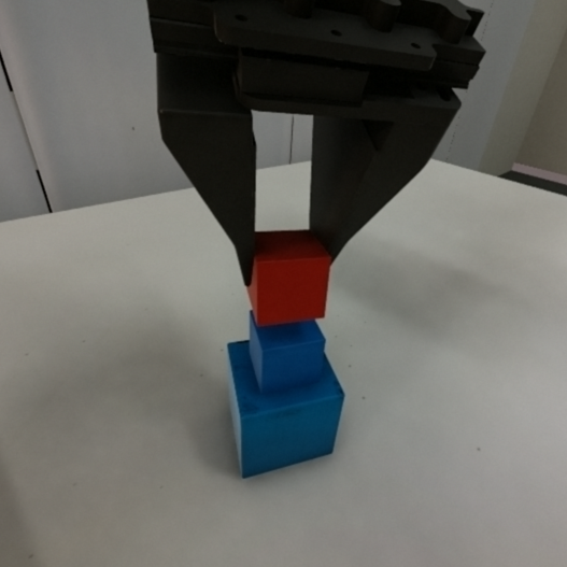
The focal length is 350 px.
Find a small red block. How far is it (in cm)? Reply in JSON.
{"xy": [296, 265], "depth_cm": 13.2}
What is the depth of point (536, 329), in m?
0.323
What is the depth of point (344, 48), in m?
0.076
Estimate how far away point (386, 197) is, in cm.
12.0
